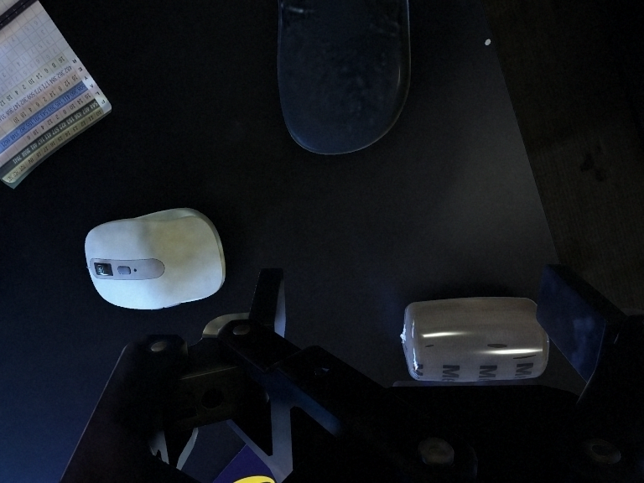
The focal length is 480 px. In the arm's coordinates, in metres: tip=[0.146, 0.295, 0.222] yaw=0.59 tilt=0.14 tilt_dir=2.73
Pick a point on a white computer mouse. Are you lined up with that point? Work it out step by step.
White computer mouse: pixel (183, 247)
Where the gripper would land: (385, 207)
Offset right in the image ≈ -0.126 m
Offset up in the image ≈ -0.019 m
Image right, in the arm's axes = (cos(yaw), sin(yaw)) = (cos(0.59), sin(0.59)) = (0.831, 0.556)
Image up, in the arm's axes = (-sin(yaw), cos(yaw)) = (-0.556, 0.831)
Move = offset right × image right + offset up × image up = -0.126 × (0.831, 0.556) + (-0.019) × (-0.556, 0.831) = (-0.094, -0.086) m
Target = tip + move = (0.146, 0.295) + (-0.094, -0.086) = (0.052, 0.209) m
Length of the move = √((-0.094)² + (-0.086)²) = 0.127 m
Lined up (within 0.02 m)? 0.127 ≥ 0.02, so no
